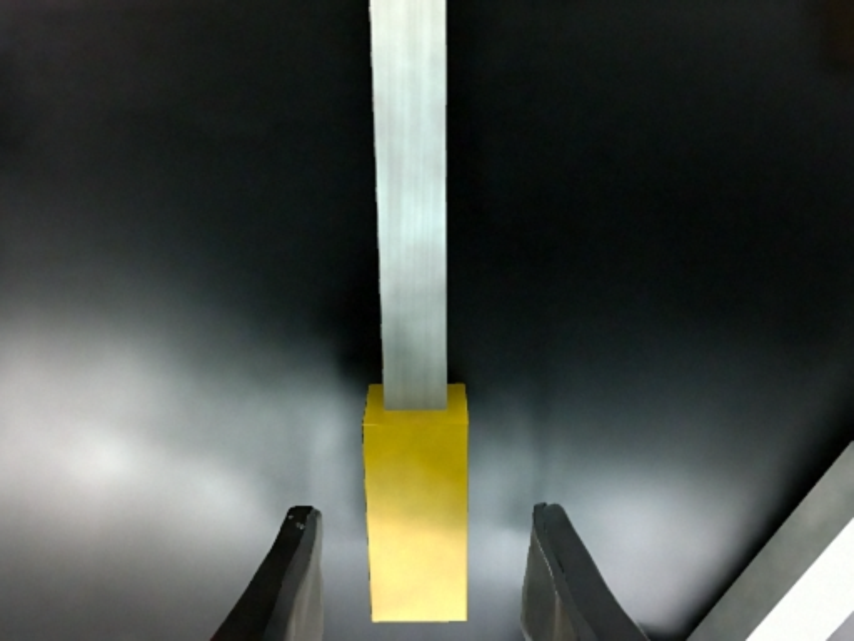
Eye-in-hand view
Query: Pixel (184, 538) - right of the hand or not?
A. Yes B. No
Result: B. No
Query: In the wrist camera image, what side-to-side and up-down translation aligns the tool tip with pixel (287, 252)?
A. 2.6 cm left, 5.3 cm up B. 2.6 cm right, 5.3 cm down C. 2.6 cm left, 5.3 cm down D. 2.6 cm right, 5.3 cm up
Result: A. 2.6 cm left, 5.3 cm up
Query: Distance between end-effector fingertips and pixel (819, 142)?
A. 4.7 cm B. 9.8 cm C. 2.2 cm
Result: B. 9.8 cm
